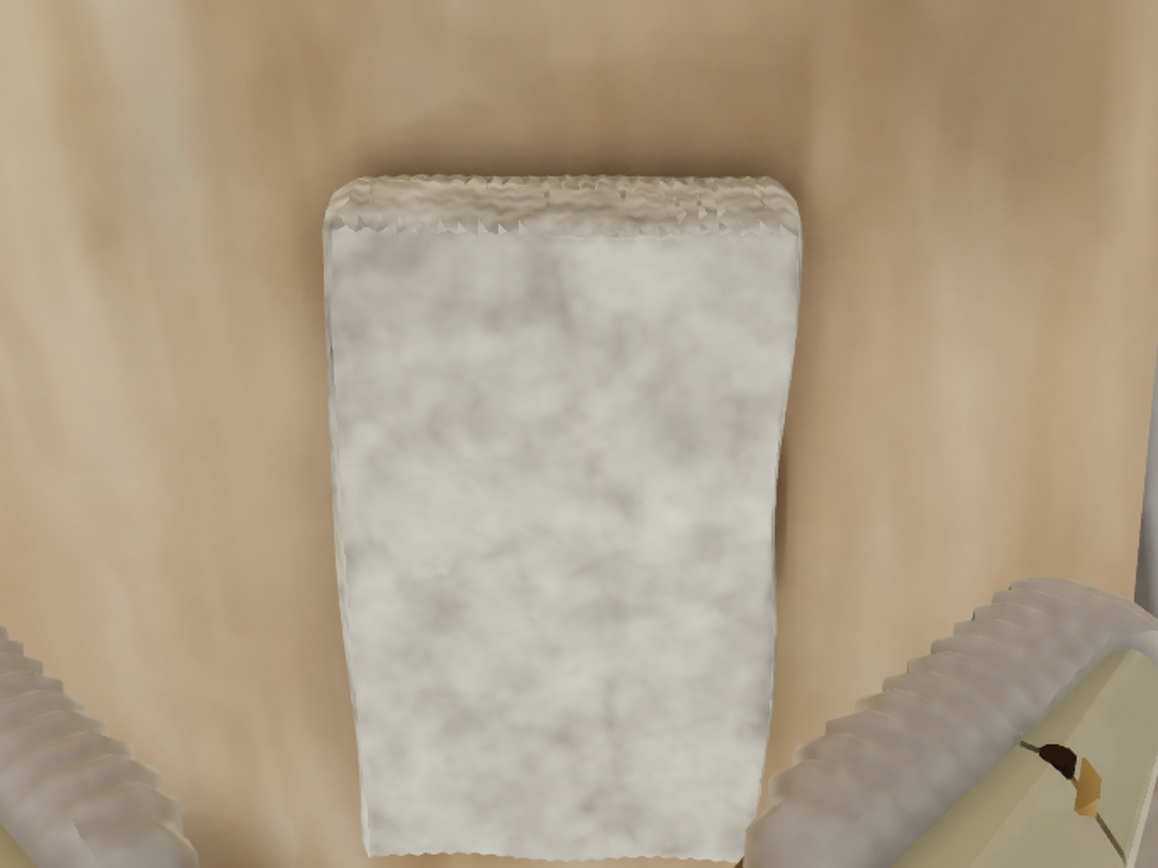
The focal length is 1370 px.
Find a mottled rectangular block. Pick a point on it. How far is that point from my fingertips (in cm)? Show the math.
Where the fingertips would meet: pixel (495, 649), depth: about 17.6 cm
Mottled rectangular block: pixel (633, 380), depth: about 19.1 cm
Ahead = object depth - fingertip depth = 19.1 - 17.6 = 1.5 cm
Right of the fingertips: about 1.9 cm
Down from the fingertips: about -3.5 cm
Straight-line distance = sqrt(ahead^2 + right^2 + down^2) = sqrt(1.5^2 + 1.9^2 + (-3.5)^2) = 4.3 cm
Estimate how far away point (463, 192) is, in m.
0.192
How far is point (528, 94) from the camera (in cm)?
20.4
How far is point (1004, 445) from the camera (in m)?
0.225
